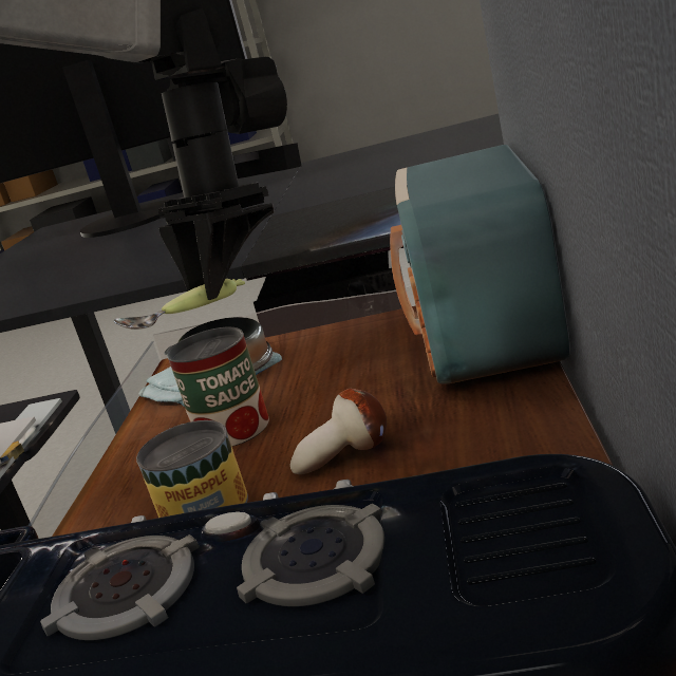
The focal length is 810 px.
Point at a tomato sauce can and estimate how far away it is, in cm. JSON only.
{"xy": [213, 368], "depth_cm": 64.6}
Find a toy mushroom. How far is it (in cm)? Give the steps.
Location: (352, 417)
Edge pixels: (318, 468), (375, 398)
Size in the image = √((375 − 318)² + (468 − 398)²) = 90 px
True size ≈ 6.7 cm
Depth = focal length × true size ÷ size in the image = 810 × 6.7 ÷ 90 = 60.3 cm
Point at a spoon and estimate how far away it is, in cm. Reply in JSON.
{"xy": [175, 304], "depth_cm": 77.9}
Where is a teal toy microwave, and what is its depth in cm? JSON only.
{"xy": [476, 314], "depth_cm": 61.6}
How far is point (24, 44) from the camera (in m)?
0.709
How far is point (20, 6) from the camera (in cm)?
67.8
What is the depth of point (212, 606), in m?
0.417
